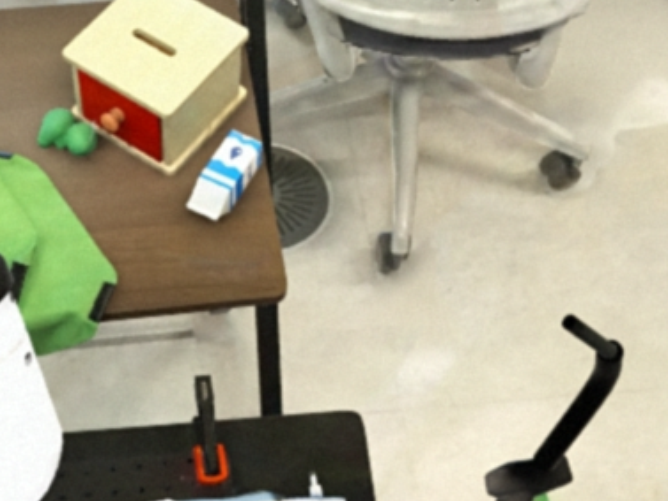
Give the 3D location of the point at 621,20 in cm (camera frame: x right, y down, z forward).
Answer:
(55.3, -44.3, 269.6)

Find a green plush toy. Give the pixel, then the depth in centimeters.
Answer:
(59, 121), 152.4 centimeters

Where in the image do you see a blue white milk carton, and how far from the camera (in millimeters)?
[243,154], 1508 millimeters

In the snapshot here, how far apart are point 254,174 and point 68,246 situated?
22.8 centimetres

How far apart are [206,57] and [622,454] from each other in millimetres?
1061

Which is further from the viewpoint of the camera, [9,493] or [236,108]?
[236,108]

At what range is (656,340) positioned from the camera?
7.555ft

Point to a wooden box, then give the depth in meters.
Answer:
[137,82], 1.463 meters

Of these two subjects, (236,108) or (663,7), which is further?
(663,7)

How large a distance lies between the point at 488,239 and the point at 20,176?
107.2 cm

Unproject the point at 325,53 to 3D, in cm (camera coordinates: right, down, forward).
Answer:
(-1.4, -29.9, 209.9)

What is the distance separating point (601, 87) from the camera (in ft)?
8.524

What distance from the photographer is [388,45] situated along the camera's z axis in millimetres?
2050

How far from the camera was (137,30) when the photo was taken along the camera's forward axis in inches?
59.39

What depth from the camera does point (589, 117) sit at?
2.556m

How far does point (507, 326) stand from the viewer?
229.3 centimetres

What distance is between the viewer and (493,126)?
2526mm

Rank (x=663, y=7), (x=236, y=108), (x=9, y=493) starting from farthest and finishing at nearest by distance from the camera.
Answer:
(x=663, y=7), (x=236, y=108), (x=9, y=493)

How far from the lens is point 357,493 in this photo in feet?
4.347

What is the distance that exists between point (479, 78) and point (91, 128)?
1202mm
